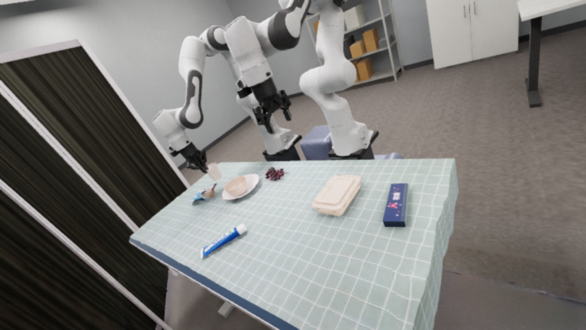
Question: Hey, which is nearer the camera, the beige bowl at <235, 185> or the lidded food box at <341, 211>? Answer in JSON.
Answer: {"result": "lidded food box"}

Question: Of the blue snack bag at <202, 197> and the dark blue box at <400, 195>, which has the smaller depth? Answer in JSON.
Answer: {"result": "dark blue box"}

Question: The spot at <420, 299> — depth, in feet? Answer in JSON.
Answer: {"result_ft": 1.7}

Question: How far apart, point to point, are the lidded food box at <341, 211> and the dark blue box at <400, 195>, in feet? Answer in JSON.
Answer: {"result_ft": 0.6}

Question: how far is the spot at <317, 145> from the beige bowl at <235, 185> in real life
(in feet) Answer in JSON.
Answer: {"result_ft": 1.6}

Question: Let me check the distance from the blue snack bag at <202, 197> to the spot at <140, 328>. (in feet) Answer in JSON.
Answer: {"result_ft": 2.6}

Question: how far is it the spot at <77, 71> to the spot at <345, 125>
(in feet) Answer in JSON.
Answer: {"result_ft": 5.9}

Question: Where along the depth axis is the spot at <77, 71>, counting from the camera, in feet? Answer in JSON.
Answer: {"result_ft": 5.4}

